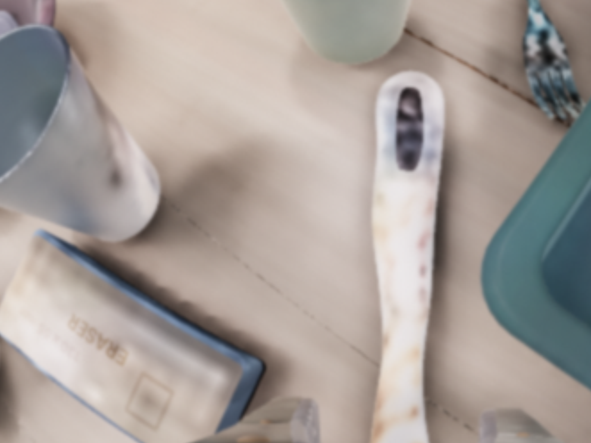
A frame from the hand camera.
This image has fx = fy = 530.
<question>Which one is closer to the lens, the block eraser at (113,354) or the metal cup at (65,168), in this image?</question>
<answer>The metal cup.</answer>
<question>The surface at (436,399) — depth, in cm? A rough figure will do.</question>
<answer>Approximately 21 cm.</answer>
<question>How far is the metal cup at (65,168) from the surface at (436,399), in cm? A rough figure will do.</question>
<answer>That's roughly 18 cm.</answer>
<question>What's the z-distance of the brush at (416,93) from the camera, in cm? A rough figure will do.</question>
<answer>The camera is 24 cm from the brush at (416,93).</answer>
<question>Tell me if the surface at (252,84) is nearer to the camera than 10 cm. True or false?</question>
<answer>false</answer>
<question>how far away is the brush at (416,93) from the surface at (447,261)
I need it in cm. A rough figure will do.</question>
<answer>Close to 8 cm.</answer>
